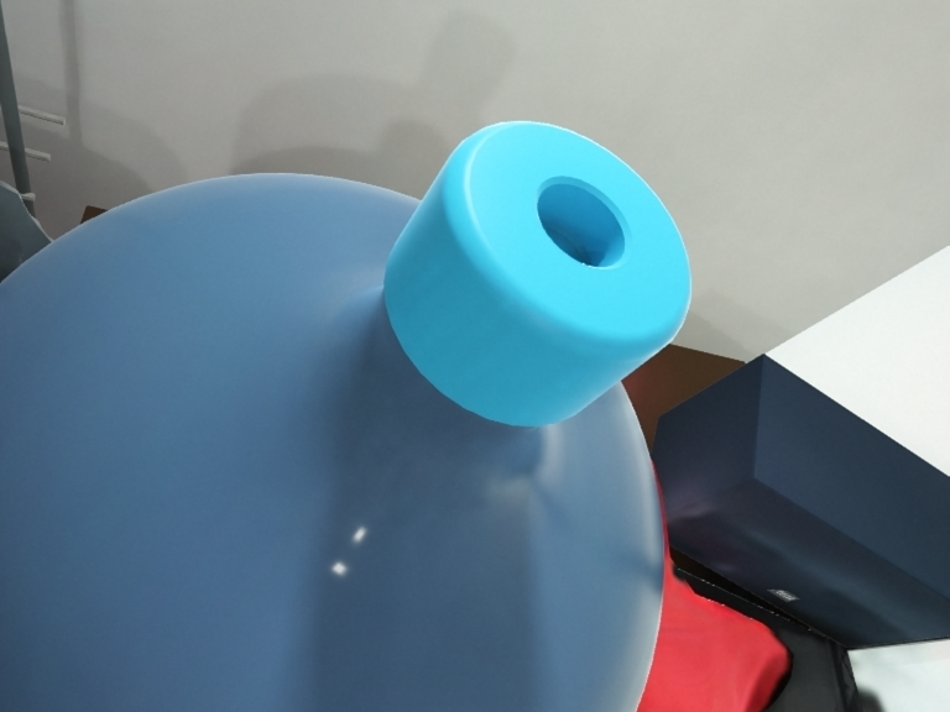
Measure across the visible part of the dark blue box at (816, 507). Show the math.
True size: about 21.8 cm
Endpoints: (758, 596), (871, 424)
Size in the image = sqrt((871 - 758)^2 + (596 - 424)^2) = 206 px
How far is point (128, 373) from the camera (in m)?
0.175
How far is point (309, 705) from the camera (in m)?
0.157
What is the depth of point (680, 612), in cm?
58.5
